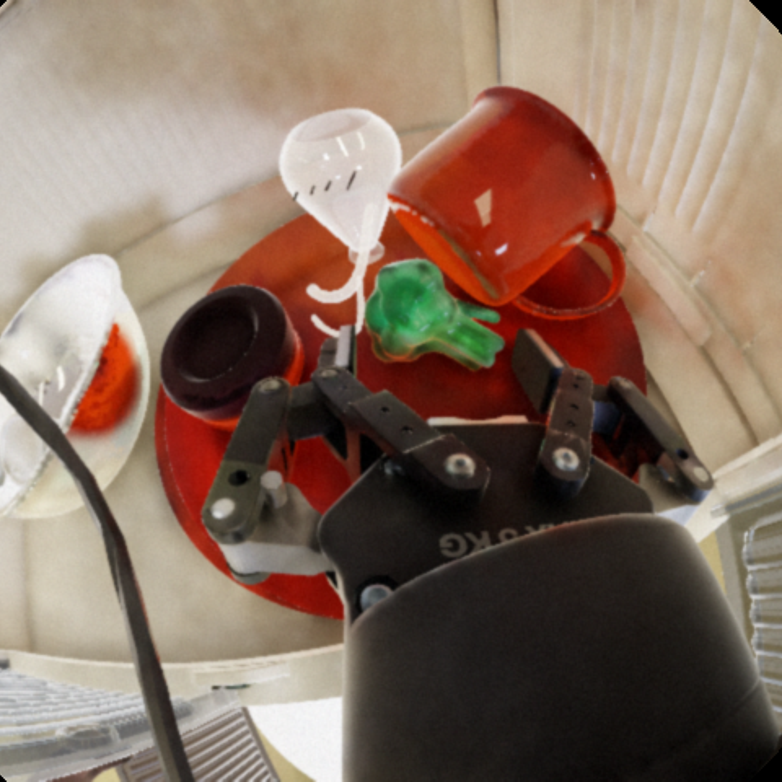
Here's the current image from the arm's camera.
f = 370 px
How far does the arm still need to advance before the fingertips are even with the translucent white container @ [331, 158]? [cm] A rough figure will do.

approximately 2 centimeters

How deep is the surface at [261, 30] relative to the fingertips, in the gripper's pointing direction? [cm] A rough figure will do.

approximately 7 centimeters

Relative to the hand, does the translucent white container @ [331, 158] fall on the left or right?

left

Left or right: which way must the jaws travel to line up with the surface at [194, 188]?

left

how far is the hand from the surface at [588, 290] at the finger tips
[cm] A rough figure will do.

approximately 9 centimeters

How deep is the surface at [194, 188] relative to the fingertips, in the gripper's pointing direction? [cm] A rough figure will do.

approximately 10 centimeters

